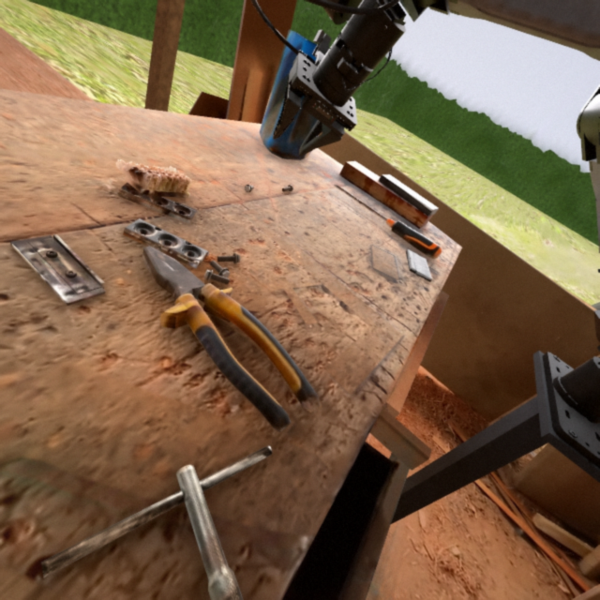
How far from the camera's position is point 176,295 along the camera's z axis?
11.51 inches

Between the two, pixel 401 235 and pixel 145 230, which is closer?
pixel 145 230

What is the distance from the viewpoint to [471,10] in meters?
0.329

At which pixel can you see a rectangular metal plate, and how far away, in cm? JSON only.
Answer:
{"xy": [67, 282], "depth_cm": 26.7}

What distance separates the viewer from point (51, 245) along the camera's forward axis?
0.945 feet

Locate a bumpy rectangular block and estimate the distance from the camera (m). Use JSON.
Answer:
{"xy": [153, 176], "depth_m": 0.394}

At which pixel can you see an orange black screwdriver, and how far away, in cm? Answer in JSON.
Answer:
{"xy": [432, 248], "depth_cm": 68.3}

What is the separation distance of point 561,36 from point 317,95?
0.249 metres

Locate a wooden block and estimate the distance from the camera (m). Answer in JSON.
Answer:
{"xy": [352, 175], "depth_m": 0.870}

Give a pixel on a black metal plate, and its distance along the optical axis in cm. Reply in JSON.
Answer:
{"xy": [164, 205], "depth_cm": 41.2}

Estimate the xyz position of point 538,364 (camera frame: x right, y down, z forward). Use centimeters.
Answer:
(38.2, 10.3, 51.3)

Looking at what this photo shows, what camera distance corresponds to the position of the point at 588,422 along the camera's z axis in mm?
416

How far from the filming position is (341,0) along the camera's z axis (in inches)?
14.05

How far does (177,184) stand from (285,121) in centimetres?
17.3

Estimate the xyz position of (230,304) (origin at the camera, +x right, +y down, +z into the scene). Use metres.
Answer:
(-0.065, 0.004, 0.297)

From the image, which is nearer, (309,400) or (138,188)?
(309,400)

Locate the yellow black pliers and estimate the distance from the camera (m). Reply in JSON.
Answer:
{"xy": [233, 312], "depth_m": 0.294}

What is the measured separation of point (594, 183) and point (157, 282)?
18.68 inches

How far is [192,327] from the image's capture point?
274 mm

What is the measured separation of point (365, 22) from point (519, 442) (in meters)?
0.601

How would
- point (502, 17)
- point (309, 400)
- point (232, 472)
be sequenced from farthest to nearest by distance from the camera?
point (502, 17)
point (309, 400)
point (232, 472)

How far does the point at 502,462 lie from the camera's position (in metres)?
0.514

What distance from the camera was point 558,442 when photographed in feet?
1.245
